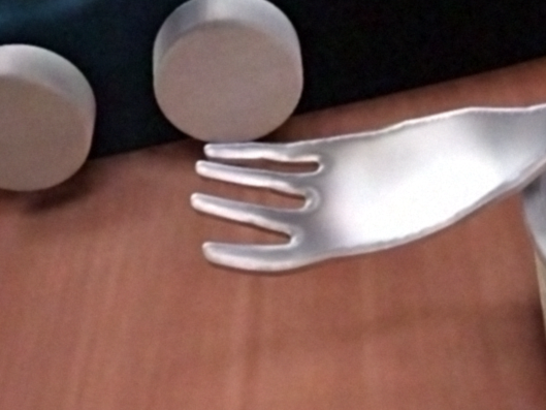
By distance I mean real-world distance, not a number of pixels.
distance between the point at (122, 187) and the point at (237, 317):
5 centimetres
distance between the point at (347, 175) and the point at (164, 237):
6 centimetres
distance between the point at (346, 20) and the point at (406, 409):
8 centimetres
measured depth of the point at (237, 317):
18 centimetres
lens-to-point at (346, 20) distance:
20 centimetres
the point at (104, 42)-the point at (347, 175) closer to camera:
the point at (347, 175)
the point at (164, 237) depth estimate:
20 centimetres
